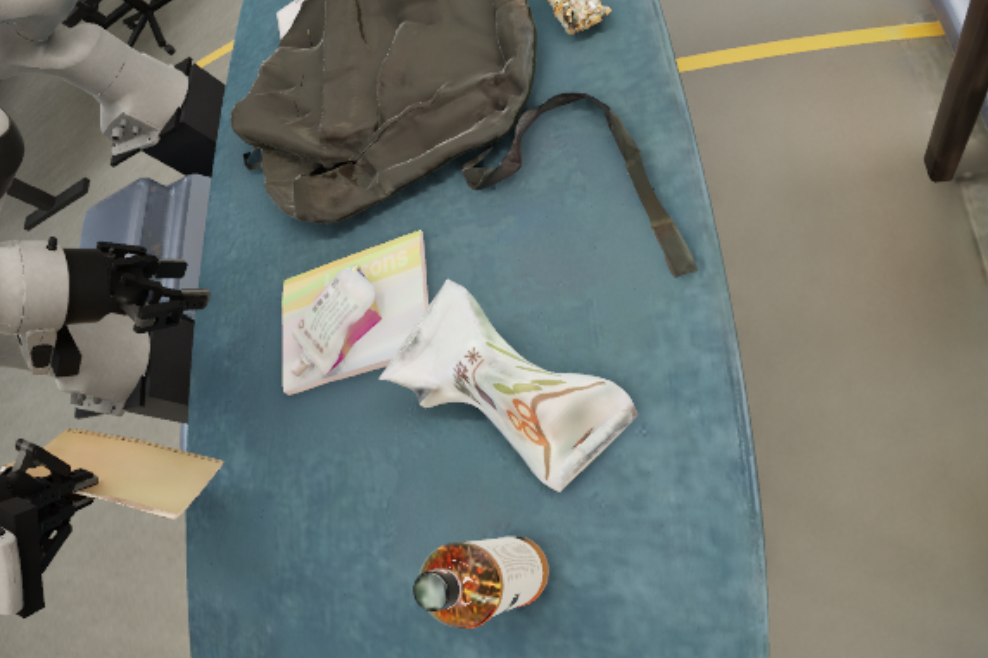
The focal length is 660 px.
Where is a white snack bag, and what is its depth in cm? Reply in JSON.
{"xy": [463, 368], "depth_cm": 60.9}
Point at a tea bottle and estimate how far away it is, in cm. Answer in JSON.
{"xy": [501, 569], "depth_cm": 49.2}
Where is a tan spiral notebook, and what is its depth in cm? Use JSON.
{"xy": [113, 456], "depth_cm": 64.0}
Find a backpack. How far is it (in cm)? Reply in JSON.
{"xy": [417, 97], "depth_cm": 79.0}
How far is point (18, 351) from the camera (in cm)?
74.8
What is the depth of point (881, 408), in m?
1.130
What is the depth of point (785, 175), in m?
1.323
